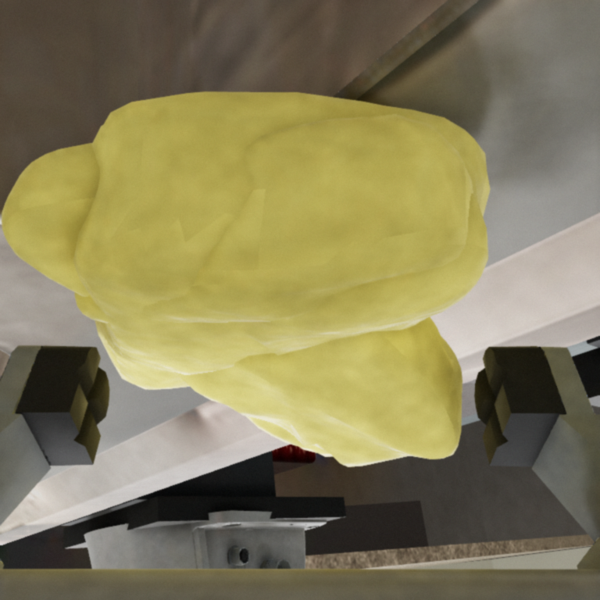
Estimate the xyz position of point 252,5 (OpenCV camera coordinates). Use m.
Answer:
(-0.010, -0.062, 0.131)

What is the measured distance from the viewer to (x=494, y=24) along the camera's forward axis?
0.308ft

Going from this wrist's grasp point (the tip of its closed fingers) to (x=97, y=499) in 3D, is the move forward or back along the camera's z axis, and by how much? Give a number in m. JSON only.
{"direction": "forward", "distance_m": 0.228}

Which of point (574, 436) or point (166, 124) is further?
point (574, 436)

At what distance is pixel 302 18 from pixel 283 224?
60mm

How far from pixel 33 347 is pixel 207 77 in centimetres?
6.9

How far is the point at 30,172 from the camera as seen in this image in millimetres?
88

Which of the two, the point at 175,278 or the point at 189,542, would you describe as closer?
the point at 175,278

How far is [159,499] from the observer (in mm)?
478

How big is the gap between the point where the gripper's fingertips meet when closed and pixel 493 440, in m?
0.042

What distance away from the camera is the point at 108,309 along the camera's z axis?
10.0cm

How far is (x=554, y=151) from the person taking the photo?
0.410 ft

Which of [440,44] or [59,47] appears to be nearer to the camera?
[440,44]

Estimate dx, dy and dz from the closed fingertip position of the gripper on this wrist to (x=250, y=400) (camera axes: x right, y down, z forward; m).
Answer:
(-0.009, 0.009, 0.003)

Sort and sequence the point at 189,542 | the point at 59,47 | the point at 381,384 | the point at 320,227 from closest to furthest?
the point at 320,227, the point at 381,384, the point at 59,47, the point at 189,542

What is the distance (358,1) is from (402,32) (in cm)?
1.4

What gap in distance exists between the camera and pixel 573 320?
17.1 cm

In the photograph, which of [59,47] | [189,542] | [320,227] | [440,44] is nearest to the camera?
[320,227]

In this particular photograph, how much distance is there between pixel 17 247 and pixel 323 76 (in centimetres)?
5.8

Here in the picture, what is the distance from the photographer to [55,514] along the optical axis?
391 millimetres

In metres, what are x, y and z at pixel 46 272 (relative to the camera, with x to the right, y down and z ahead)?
(-0.039, -0.004, 0.098)

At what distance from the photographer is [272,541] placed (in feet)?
1.860

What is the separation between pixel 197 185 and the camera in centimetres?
7.8

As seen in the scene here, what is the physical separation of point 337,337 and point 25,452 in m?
0.059

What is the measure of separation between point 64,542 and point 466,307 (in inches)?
20.84

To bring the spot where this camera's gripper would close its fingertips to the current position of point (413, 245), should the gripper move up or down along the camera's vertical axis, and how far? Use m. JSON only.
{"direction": "up", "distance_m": 0.019}

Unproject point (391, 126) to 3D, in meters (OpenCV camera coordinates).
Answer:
(0.011, -0.021, 0.078)
